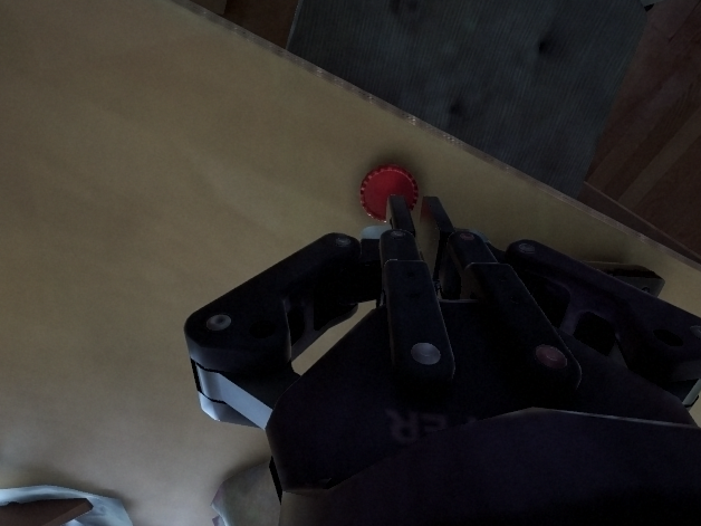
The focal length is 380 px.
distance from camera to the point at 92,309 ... 26 cm
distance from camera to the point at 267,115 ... 19 cm
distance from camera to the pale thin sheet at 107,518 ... 39 cm
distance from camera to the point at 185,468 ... 35 cm
